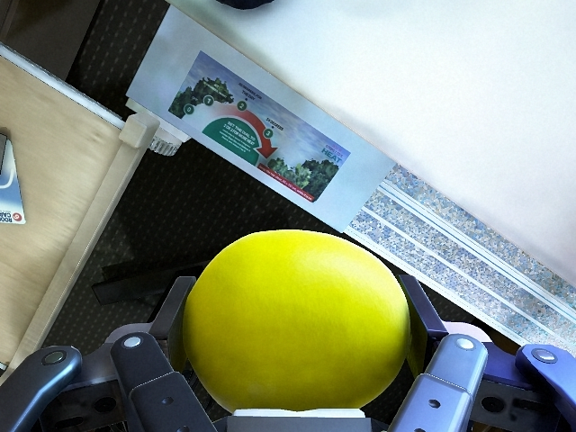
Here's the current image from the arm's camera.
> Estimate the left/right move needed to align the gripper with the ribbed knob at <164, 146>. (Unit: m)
left by 0.154 m
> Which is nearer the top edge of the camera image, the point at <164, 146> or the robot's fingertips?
the point at <164, 146>
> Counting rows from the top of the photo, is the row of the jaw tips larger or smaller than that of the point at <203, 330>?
smaller
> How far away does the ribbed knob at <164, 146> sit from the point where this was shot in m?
~0.477 m
